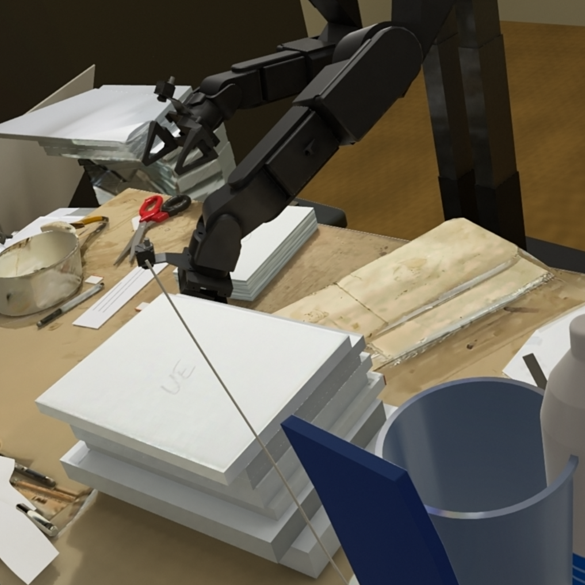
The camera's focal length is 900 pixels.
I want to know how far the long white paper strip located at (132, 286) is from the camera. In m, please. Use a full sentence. The camera's distance to the long white paper strip located at (132, 286) comes out to 1.45 meters.
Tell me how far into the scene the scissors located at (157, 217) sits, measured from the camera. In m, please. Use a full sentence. The camera depth at the scissors located at (157, 217) is 1.62 meters.
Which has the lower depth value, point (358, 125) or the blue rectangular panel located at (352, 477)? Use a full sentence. Of point (358, 125) and the blue rectangular panel located at (352, 477), the camera is closer to the blue rectangular panel located at (352, 477).
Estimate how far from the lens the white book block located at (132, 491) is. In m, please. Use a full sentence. In this image, the depth of the white book block located at (132, 491) is roughly 0.96 meters.
